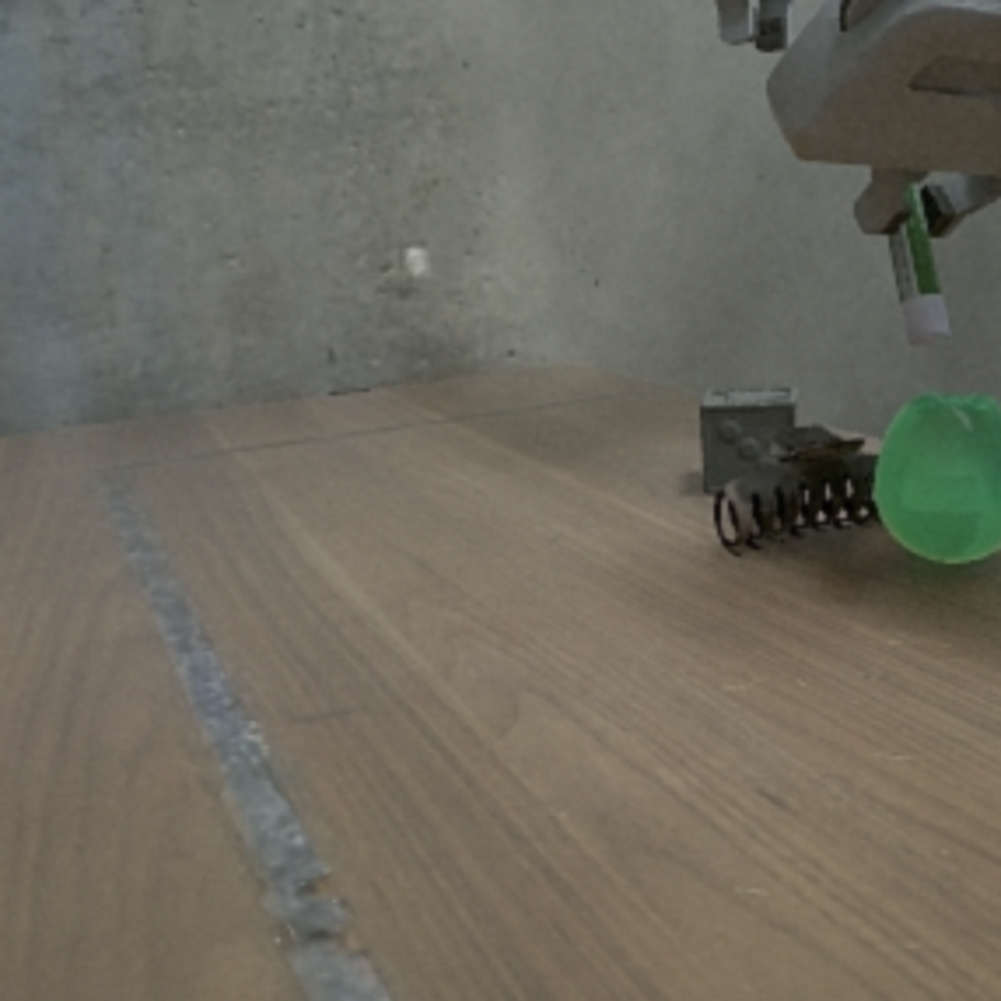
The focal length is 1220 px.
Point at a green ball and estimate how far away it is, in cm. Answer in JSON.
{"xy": [936, 498], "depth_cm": 52.9}
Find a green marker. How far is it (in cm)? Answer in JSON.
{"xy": [915, 302], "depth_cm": 52.3}
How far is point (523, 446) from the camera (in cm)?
89.0
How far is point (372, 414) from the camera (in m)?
1.069
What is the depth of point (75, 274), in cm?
110.3
